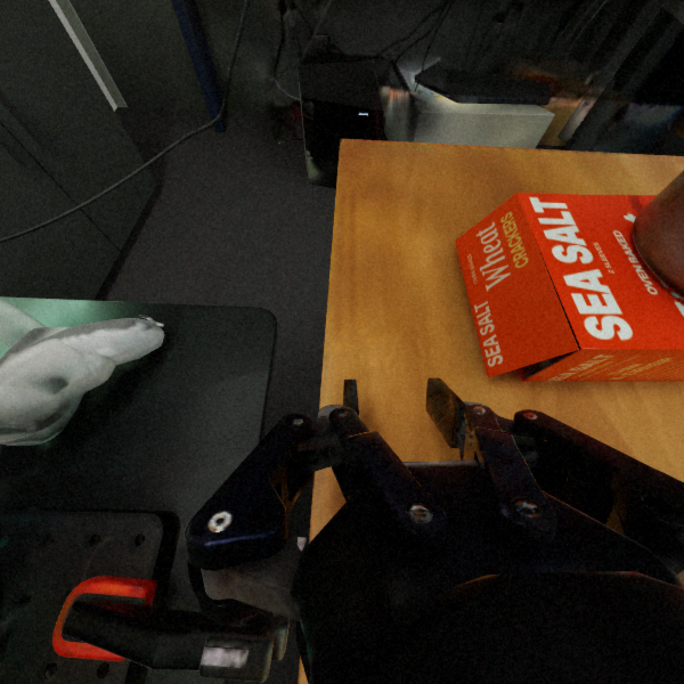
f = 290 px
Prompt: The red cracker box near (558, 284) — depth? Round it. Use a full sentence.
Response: The z-distance from the camera to the red cracker box near (558, 284) is 18 cm.

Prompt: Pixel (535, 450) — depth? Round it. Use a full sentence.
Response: The z-distance from the camera to pixel (535, 450) is 12 cm.

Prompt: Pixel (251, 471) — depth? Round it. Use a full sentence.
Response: The z-distance from the camera to pixel (251, 471) is 9 cm.

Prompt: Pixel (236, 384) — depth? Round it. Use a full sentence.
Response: The z-distance from the camera to pixel (236, 384) is 21 cm.

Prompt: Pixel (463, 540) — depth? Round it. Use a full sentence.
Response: The z-distance from the camera to pixel (463, 540) is 7 cm.

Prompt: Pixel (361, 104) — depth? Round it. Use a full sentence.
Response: The z-distance from the camera to pixel (361, 104) is 116 cm.

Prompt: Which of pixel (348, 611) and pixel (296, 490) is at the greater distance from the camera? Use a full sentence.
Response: For pixel (348, 611) versus pixel (296, 490), the deeper object is pixel (296, 490).

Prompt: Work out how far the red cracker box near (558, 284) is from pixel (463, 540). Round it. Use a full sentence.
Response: The red cracker box near (558, 284) and pixel (463, 540) are 18 cm apart.

